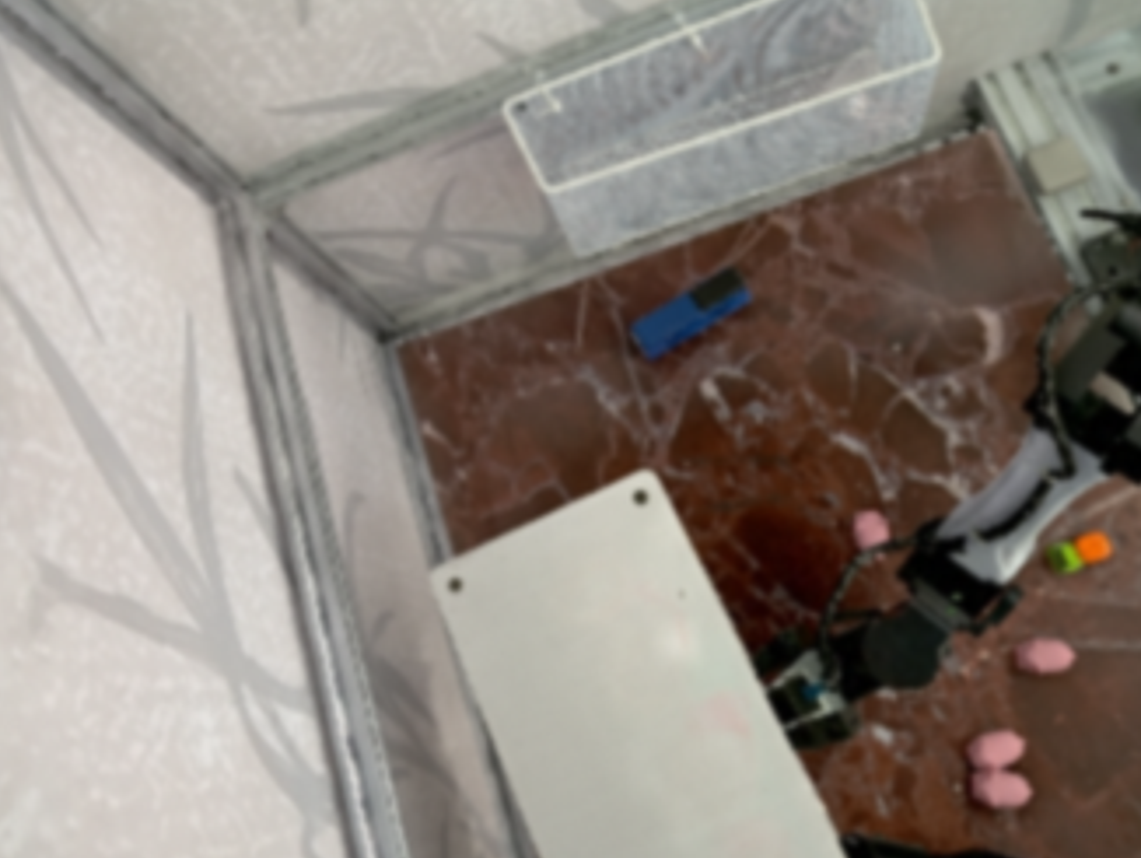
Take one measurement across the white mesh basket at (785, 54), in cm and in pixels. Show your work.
True span ≈ 34.5 cm
Edge pixels: (546, 197), (927, 11)
Span in the image = √((927 - 546)² + (197 - 11)²) = 424 px
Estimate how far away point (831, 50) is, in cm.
105.2
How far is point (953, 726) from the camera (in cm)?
107.1
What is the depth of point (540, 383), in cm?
127.7
